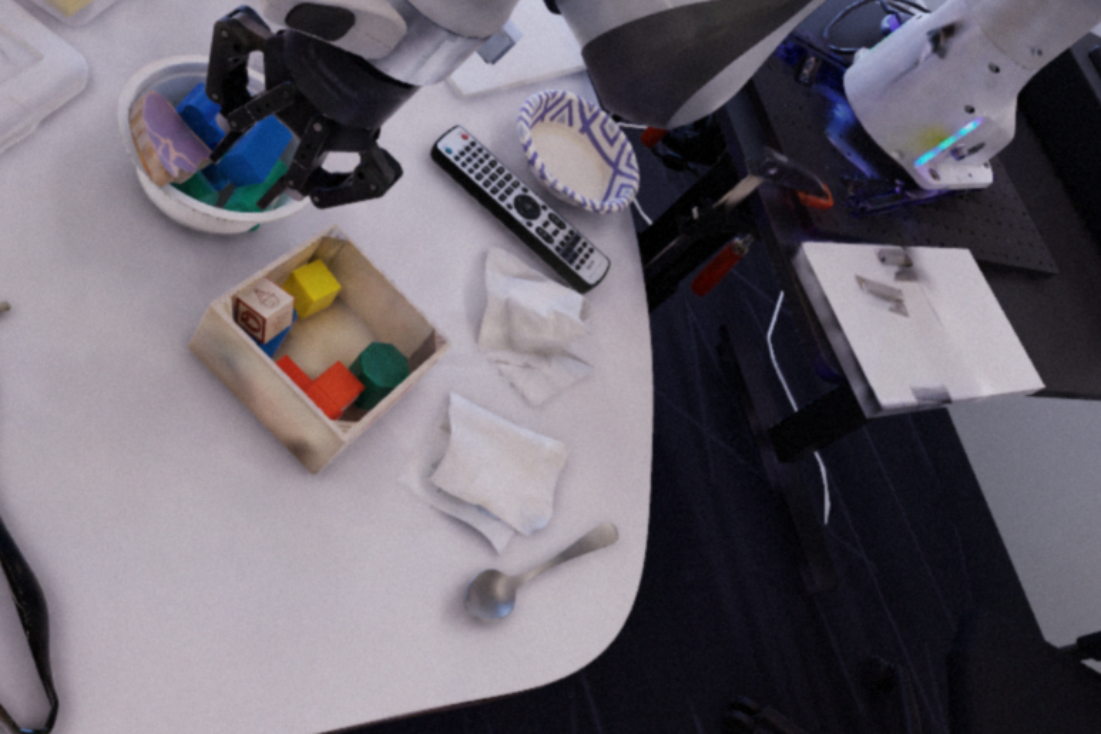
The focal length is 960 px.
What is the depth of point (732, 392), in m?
2.169
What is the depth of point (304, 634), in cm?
64.4
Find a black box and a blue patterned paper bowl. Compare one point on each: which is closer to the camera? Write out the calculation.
Black box: pixel (1066, 91), depth: about 138.8 cm
Blue patterned paper bowl: pixel (556, 140), depth: about 103.4 cm
Depths: 103.4 < 138.8
Answer: blue patterned paper bowl
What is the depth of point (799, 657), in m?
1.895
